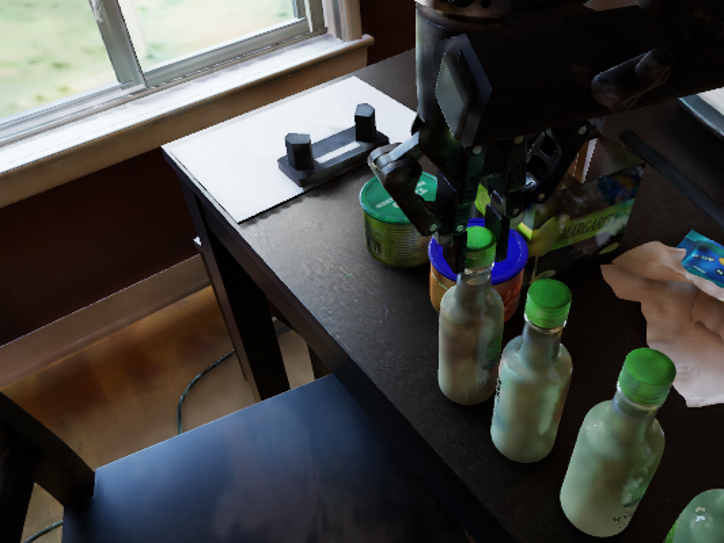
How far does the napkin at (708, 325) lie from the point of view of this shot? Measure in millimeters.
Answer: 540 mm
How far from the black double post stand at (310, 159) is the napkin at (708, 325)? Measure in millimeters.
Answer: 449 mm
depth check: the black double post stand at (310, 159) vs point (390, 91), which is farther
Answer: point (390, 91)
